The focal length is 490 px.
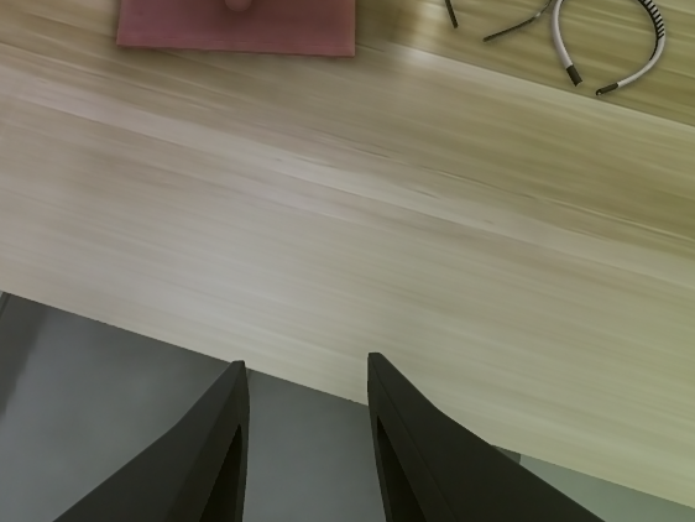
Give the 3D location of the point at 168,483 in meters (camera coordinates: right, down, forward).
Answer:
(-0.025, 0.030, 0.066)

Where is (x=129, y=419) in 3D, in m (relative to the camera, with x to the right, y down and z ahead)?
(-0.499, 0.361, 1.093)

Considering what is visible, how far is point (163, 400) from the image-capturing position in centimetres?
110.9

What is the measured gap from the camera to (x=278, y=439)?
1125 mm

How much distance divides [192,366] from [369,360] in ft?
3.61

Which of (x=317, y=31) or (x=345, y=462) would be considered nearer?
(x=317, y=31)

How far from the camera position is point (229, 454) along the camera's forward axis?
105mm

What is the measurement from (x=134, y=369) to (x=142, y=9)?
0.87 meters

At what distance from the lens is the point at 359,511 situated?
1.12 metres

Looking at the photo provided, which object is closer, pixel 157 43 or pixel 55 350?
pixel 157 43

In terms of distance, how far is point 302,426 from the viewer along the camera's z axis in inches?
44.72

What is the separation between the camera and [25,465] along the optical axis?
3.450ft

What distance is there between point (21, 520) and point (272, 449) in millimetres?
555

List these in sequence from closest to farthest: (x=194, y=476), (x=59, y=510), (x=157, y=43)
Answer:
(x=194, y=476)
(x=157, y=43)
(x=59, y=510)

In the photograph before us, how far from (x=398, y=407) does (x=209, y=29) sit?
486 millimetres

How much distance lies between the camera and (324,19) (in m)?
0.49

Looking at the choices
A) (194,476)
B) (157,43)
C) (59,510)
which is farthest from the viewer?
(59,510)

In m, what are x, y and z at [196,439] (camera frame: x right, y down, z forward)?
(-0.024, 0.029, 0.078)

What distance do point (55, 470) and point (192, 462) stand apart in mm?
1246

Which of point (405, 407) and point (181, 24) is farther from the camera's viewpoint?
point (181, 24)

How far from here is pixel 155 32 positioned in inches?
18.24

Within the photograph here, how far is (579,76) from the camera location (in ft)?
1.68

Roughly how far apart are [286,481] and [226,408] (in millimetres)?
1128
